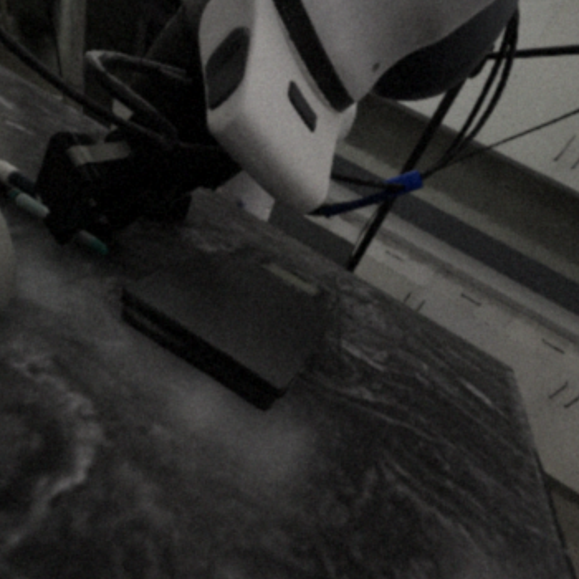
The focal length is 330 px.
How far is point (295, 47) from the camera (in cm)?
14.2
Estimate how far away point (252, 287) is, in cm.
27.7
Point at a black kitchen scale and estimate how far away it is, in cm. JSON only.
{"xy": [244, 313], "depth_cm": 24.1}
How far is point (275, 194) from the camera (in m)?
0.156
